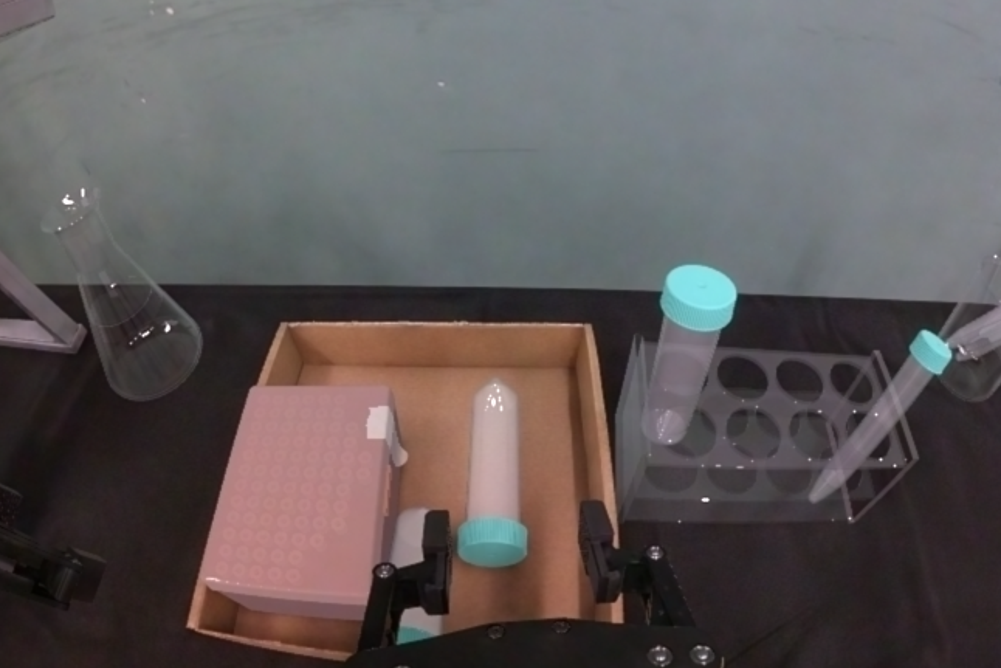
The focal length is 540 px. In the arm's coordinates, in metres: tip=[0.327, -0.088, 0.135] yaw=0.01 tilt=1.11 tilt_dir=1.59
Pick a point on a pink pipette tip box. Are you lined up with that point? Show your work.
Pink pipette tip box: pixel (304, 502)
Going straight down, the gripper lands at: (511, 611)
Gap right in the picture ≈ -0.095 m
Gap up in the picture ≈ 0.038 m
Picture right, in the arm's axes = (cos(yaw), sin(yaw)) = (cos(0.01), sin(0.01)) = (1.000, 0.010)
Picture up, in the arm's axes = (-sin(yaw), cos(yaw)) = (-0.010, 1.000)
Move = gap right × picture right + gap up × picture up = -0.095 × (1.000, 0.010) + 0.038 × (-0.010, 1.000) = (-0.095, 0.037) m
New position = tip + move = (0.327, -0.088) + (-0.095, 0.037) = (0.232, -0.051) m
Length of the move = √((-0.095)² + 0.037²) = 0.102 m
Lined up (within 0.02 m)? 0.102 ≥ 0.02, so no
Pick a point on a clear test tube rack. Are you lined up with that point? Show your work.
Clear test tube rack: pixel (755, 451)
Going straight down, the gripper lands at: (511, 611)
Gap right in the picture ≈ 0.139 m
Gap up in the picture ≈ 0.061 m
Picture right, in the arm's axes = (cos(yaw), sin(yaw)) = (cos(0.01), sin(0.01)) = (1.000, 0.010)
Picture up, in the arm's axes = (-sin(yaw), cos(yaw)) = (-0.010, 1.000)
Move = gap right × picture right + gap up × picture up = 0.139 × (1.000, 0.010) + 0.061 × (-0.010, 1.000) = (0.138, 0.062) m
New position = tip + move = (0.327, -0.088) + (0.138, 0.062) = (0.465, -0.026) m
Length of the move = √(0.138² + 0.062²) = 0.151 m
Lined up (within 0.02 m)? 0.151 ≥ 0.02, so no
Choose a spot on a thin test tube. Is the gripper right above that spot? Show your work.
Thin test tube: pixel (890, 411)
Going straight down, the gripper lands at: (511, 611)
Gap right in the picture ≈ 0.195 m
Gap up in the picture ≈ 0.042 m
Picture right, in the arm's axes = (cos(yaw), sin(yaw)) = (cos(0.01), sin(0.01)) = (1.000, 0.010)
Picture up, in the arm's axes = (-sin(yaw), cos(yaw)) = (-0.010, 1.000)
Move = gap right × picture right + gap up × picture up = 0.195 × (1.000, 0.010) + 0.042 × (-0.010, 1.000) = (0.195, 0.044) m
New position = tip + move = (0.327, -0.088) + (0.195, 0.044) = (0.522, -0.044) m
Length of the move = √(0.195² + 0.044²) = 0.200 m
Lined up (within 0.02 m)? 0.200 ≥ 0.02, so no
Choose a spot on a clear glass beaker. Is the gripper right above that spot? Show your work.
Clear glass beaker: pixel (972, 369)
Going straight down, the gripper lands at: (511, 611)
Gap right in the picture ≈ 0.358 m
Gap up in the picture ≈ 0.092 m
Picture right, in the arm's axes = (cos(yaw), sin(yaw)) = (cos(0.01), sin(0.01)) = (1.000, 0.010)
Picture up, in the arm's axes = (-sin(yaw), cos(yaw)) = (-0.010, 1.000)
Move = gap right × picture right + gap up × picture up = 0.358 × (1.000, 0.010) + 0.092 × (-0.010, 1.000) = (0.357, 0.096) m
New position = tip + move = (0.327, -0.088) + (0.357, 0.096) = (0.684, 0.008) m
Length of the move = √(0.357² + 0.096²) = 0.370 m
Lined up (within 0.02 m)? 0.370 ≥ 0.02, so no
